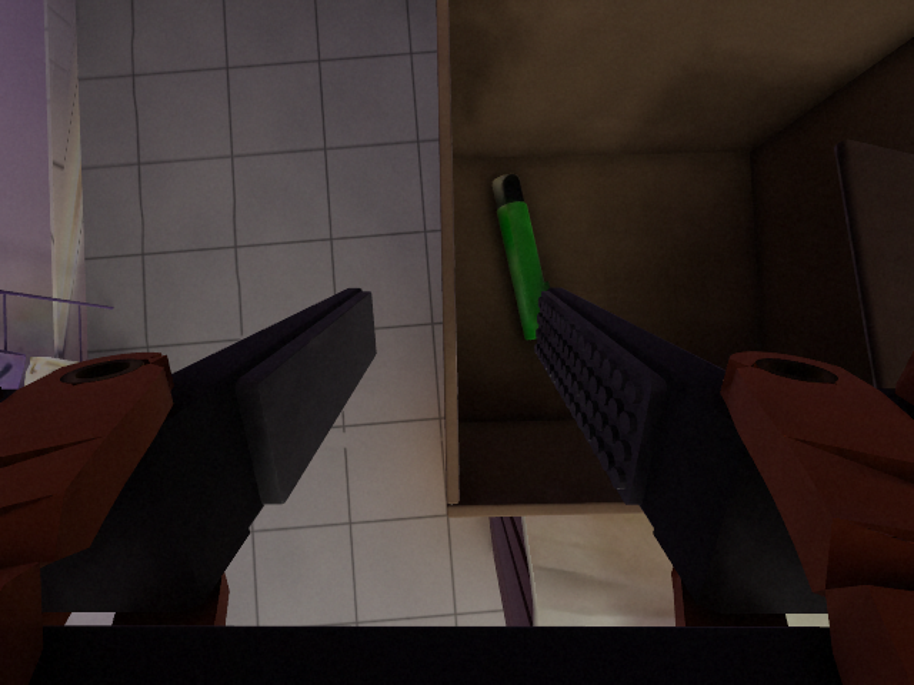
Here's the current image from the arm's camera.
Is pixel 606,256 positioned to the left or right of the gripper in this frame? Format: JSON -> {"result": "right"}
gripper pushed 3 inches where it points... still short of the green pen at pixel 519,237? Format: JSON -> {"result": true}
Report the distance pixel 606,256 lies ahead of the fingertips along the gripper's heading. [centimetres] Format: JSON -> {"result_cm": 14.8}
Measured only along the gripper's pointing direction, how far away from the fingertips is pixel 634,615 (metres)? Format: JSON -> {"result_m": 0.058}
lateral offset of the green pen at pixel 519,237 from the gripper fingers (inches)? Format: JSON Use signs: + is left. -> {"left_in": -1.6}
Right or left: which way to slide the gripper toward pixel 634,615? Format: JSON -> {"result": "right"}
